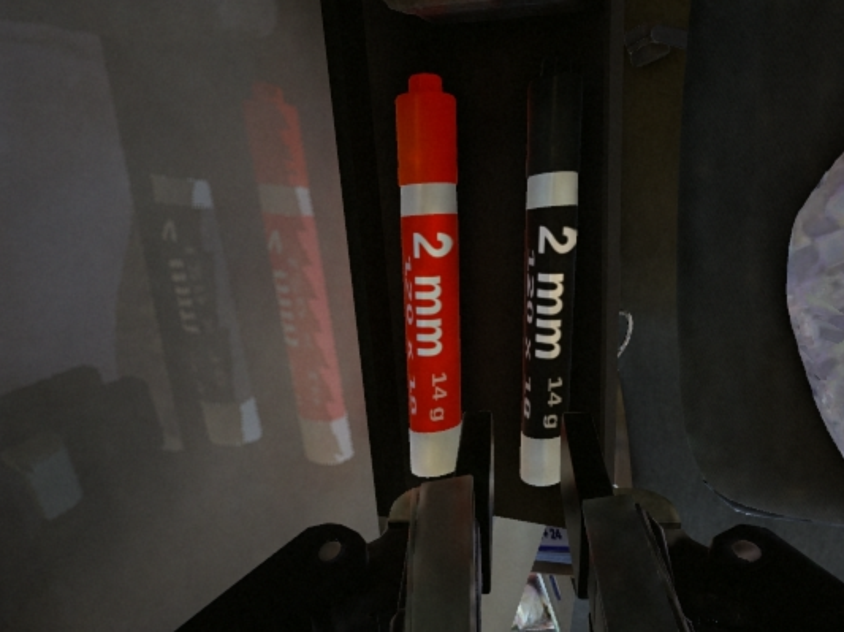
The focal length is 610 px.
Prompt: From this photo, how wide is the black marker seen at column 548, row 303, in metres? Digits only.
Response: 0.014

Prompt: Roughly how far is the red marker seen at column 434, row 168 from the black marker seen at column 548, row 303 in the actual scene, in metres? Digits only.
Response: 0.049

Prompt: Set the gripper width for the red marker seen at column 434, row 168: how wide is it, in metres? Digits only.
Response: 0.017

